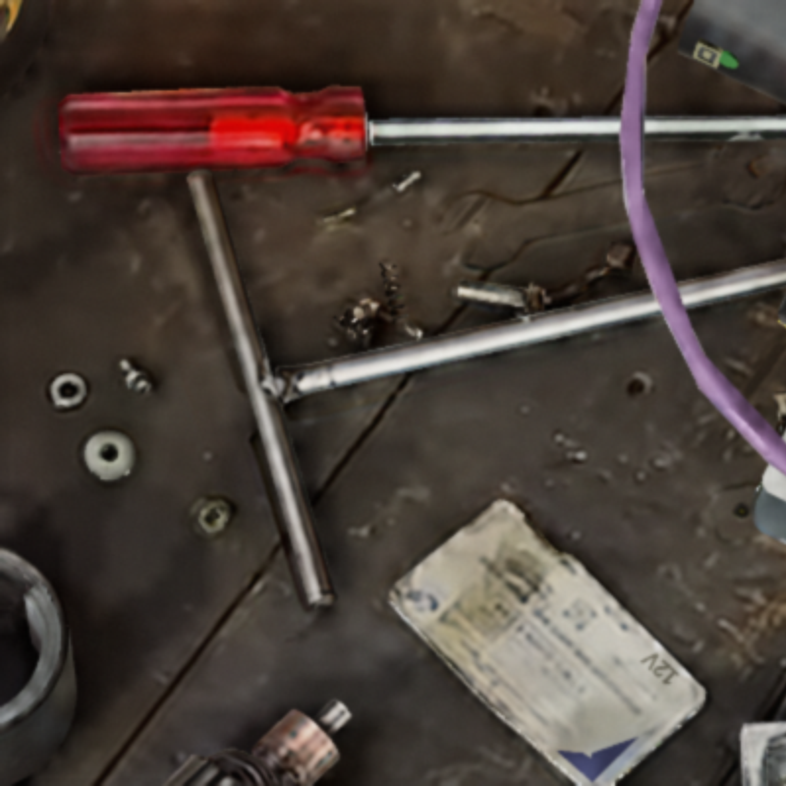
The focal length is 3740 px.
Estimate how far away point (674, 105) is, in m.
1.169
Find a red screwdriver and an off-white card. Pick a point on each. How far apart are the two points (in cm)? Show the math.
Red screwdriver: at (128, 122), depth ≈ 112.7 cm
Off-white card: at (590, 686), depth ≈ 108.4 cm
Gap across the image ≈ 21.7 cm
Depth gap = 112.7 − 108.4 = 4.3 cm
Distance = √(gap across the image² + depth gap²) = √(21.7² + 4.3²) = 22.1 cm
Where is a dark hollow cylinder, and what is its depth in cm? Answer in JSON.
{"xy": [42, 722], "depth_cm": 103.4}
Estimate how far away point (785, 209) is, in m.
1.158
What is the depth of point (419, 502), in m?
1.108
